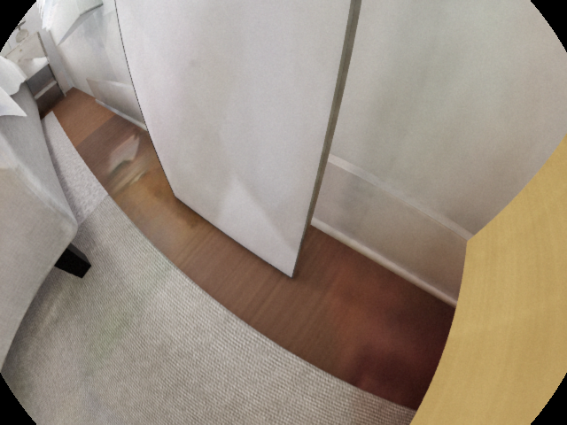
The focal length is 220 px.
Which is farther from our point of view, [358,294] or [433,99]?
[358,294]

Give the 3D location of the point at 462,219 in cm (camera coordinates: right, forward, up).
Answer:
(25.0, 24.5, -0.9)

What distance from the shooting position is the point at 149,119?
1.027ft

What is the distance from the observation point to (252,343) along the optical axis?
329 mm

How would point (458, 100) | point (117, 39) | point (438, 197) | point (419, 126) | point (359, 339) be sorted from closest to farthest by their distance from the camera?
point (458, 100) < point (419, 126) < point (438, 197) < point (359, 339) < point (117, 39)

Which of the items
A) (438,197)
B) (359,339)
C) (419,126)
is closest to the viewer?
(419,126)

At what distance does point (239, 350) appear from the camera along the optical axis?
32.2 centimetres

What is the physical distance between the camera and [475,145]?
17.1cm

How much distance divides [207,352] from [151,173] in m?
0.479

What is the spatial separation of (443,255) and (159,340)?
51.2cm

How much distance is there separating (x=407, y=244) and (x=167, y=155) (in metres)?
0.448

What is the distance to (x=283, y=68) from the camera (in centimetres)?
13.8

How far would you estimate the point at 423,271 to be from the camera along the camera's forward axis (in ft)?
1.173

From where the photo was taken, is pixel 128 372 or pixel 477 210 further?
pixel 128 372

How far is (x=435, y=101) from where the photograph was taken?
0.172m

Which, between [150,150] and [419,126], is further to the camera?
[150,150]

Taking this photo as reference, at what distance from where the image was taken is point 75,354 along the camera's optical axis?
0.863 ft

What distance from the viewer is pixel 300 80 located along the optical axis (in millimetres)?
138

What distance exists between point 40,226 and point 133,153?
46.0cm

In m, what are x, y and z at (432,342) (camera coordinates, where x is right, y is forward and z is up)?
(0.295, 0.322, -0.256)

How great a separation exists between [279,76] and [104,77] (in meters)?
1.025

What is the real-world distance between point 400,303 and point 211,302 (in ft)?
1.170

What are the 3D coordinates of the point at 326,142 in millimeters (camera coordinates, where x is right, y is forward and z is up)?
(33, 163, 53)
